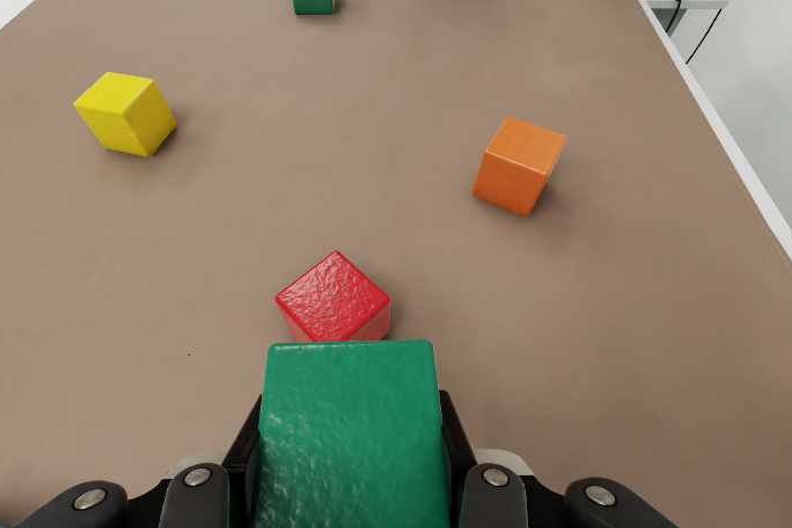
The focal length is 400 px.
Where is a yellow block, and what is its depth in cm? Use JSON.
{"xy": [133, 110], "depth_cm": 33.0}
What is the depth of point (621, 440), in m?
0.229
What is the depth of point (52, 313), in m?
0.277
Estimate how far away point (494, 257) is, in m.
0.298
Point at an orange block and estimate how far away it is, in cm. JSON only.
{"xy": [522, 173], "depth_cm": 28.7}
